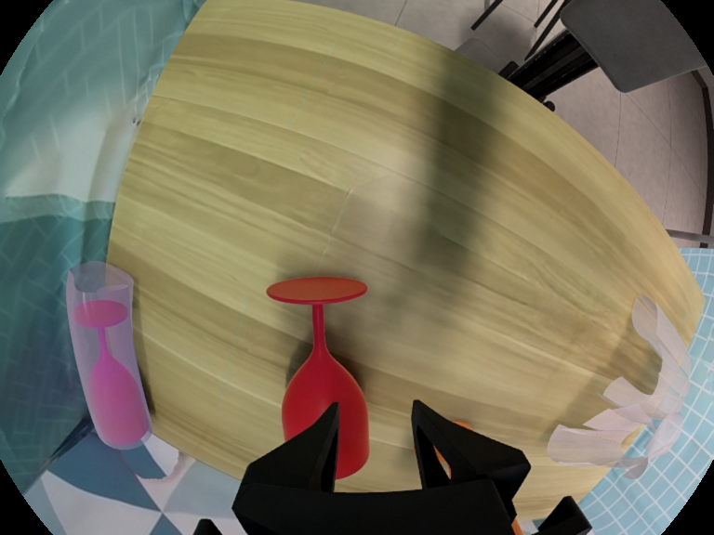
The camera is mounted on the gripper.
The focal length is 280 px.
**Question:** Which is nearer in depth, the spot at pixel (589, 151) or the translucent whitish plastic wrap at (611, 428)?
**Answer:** The spot at pixel (589, 151).

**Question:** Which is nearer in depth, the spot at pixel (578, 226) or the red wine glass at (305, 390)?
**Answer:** The red wine glass at (305, 390).

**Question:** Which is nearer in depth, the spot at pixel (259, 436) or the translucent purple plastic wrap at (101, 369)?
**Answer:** The translucent purple plastic wrap at (101, 369).

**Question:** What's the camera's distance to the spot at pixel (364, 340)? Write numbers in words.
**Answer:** Two hundred fifty-four millimetres.

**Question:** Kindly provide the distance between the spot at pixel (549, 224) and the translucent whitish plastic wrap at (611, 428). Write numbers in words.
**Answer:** Three hundred sixty-three millimetres.

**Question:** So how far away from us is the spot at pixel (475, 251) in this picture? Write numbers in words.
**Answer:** Two hundred thirty-seven millimetres.

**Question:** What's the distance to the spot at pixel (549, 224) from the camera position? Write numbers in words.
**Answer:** Two hundred thirty millimetres.

